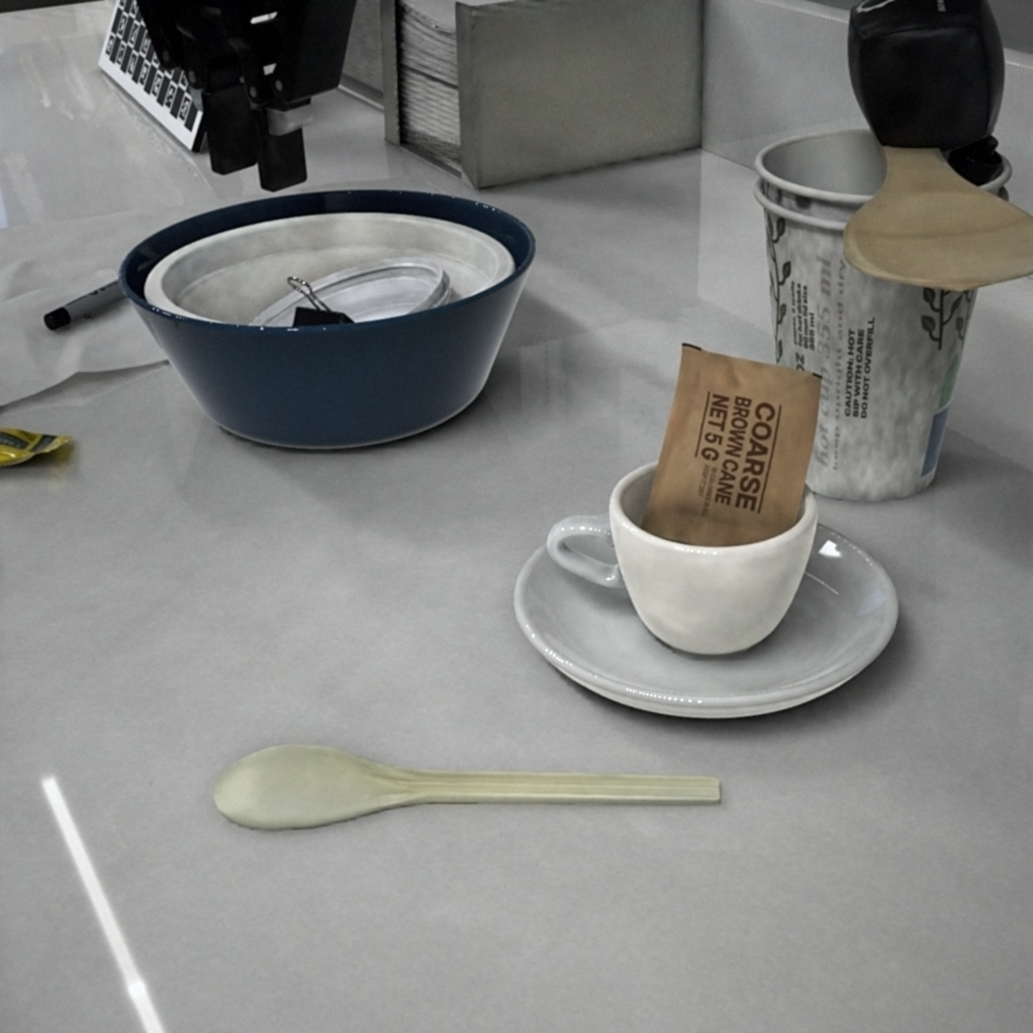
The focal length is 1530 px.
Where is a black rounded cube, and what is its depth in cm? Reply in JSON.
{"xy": [929, 89], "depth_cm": 51.5}
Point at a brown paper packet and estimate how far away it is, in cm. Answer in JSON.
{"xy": [748, 459], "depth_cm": 47.0}
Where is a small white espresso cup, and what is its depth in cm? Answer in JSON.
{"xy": [674, 580], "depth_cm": 45.1}
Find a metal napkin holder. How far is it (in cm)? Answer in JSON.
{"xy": [590, 85], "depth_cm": 95.1}
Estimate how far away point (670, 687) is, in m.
0.466
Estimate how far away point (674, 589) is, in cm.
45.3
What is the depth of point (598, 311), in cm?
76.3
